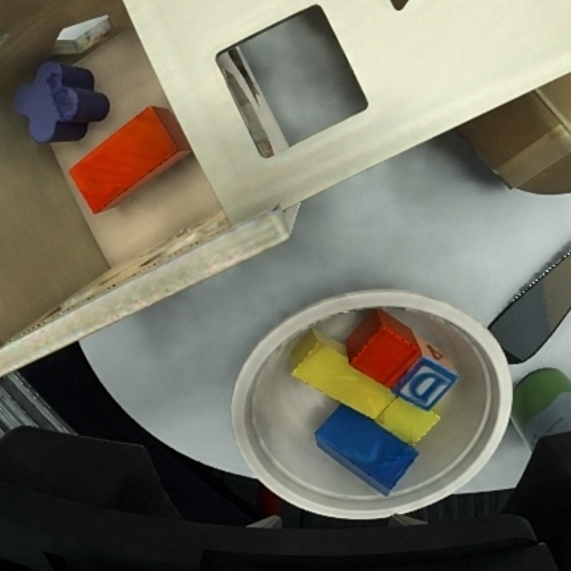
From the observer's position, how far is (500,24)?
0.108 meters

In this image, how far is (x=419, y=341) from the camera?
257mm

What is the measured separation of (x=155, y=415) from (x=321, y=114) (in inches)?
9.28

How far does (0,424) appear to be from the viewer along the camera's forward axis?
30.1cm

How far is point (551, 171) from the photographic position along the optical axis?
17.0 centimetres

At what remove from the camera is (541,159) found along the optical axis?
0.542 feet

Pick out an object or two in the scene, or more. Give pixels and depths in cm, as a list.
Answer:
- metal cake server (527, 321): 26.8 cm
- red block (127, 159): 21.6 cm
- letter block (419, 383): 24.5 cm
- long yellow block (315, 350): 25.1 cm

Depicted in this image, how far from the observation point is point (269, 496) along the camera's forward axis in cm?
48.9

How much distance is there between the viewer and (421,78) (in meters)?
0.116

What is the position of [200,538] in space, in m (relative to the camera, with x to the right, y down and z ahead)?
(-0.008, 0.022, 0.035)

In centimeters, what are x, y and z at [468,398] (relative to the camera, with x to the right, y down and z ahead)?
(10.9, 7.1, 25.7)

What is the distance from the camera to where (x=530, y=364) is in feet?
0.931

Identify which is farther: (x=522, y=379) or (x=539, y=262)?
(x=522, y=379)

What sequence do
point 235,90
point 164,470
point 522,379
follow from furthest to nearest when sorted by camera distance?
point 164,470, point 522,379, point 235,90

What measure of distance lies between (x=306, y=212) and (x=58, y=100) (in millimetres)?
151

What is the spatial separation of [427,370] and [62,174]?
0.241m

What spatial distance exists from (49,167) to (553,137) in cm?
26.2

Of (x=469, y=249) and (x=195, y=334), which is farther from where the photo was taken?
(x=195, y=334)
